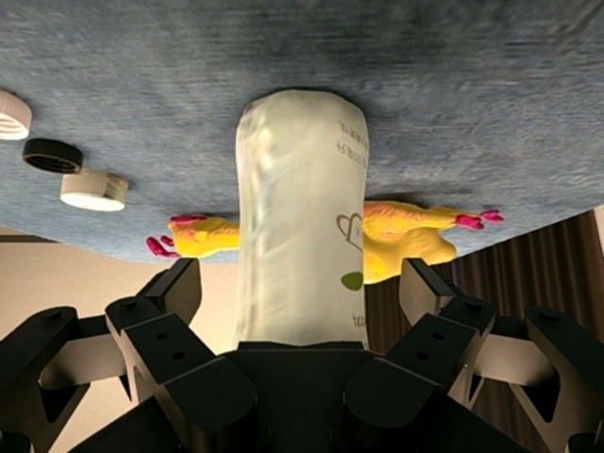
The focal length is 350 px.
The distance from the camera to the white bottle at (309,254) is 13.1 cm.
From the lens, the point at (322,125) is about 14.1 cm away.
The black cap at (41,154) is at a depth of 18.9 cm.
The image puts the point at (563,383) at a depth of 7.8 cm.
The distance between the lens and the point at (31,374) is 7.7 cm.
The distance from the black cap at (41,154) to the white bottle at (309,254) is 16.4 cm.
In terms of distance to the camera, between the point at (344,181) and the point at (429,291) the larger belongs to the point at (344,181).
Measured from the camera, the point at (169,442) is 5.8 cm away.
